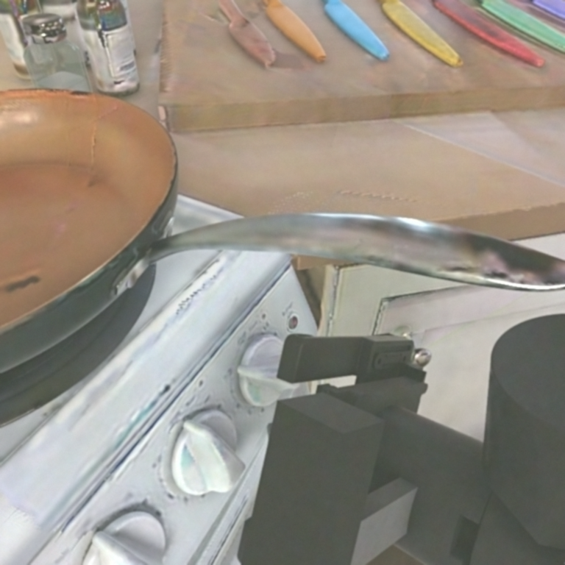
Estimate the camera's range to the blue kitchen knife at (341, 20). A rough figure will do.
=> 62 centimetres
Estimate the camera's range to pixel (255, 558). A rough figure will do.
=> 15 centimetres
Estimate the camera's range to the red kitchen knife at (482, 30). A rough figure will do.
=> 60 centimetres
Estimate the camera's range to the orange kitchen knife at (280, 20). A rough figure will do.
=> 62 centimetres
Estimate the camera's range to the spice jar at (120, 73). A rough figure will do.
=> 51 centimetres
Estimate the camera's range to the frying pan at (87, 207). A rough figure will do.
=> 35 centimetres
Would pixel (503, 458) be farther from the viewpoint than pixel (8, 229)? Yes or no?
=> No
